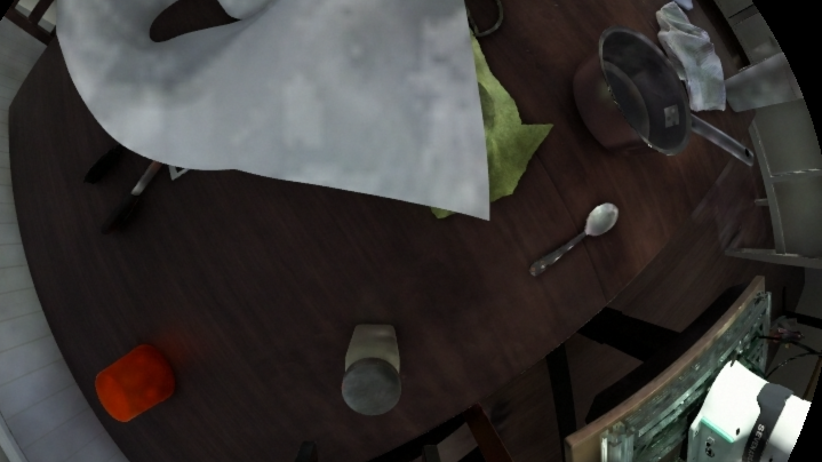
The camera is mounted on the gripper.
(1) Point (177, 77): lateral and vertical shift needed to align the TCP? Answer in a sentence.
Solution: Before approaching point (177, 77), the arm must first move 17.6cm left and 25.3cm up.
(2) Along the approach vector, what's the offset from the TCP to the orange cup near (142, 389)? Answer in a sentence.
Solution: Looking down the gripper's axis, the fingertips are behind the orange cup near (142, 389) by 11.4cm.
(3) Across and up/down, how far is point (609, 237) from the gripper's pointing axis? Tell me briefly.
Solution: It's 27.5cm right and 11.2cm up in the gripper's frame.
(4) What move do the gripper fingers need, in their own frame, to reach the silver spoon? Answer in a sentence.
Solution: Measured from the fingertips in the gripper frame, the silver spoon lies 25.3cm right, 12.3cm up and 17.1cm forward.
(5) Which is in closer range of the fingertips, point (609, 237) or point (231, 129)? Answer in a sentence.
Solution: Of the two candidates, point (609, 237) and point (231, 129), the one nearest the TCP is point (231, 129).
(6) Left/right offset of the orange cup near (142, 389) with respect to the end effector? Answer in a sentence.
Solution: The left-right offset of the orange cup near (142, 389) with respect to the end effector is 26.0cm left.
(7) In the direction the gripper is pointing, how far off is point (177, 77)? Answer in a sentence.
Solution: The remaining forward travel before the fingers are even with point (177, 77) is 8.4cm.
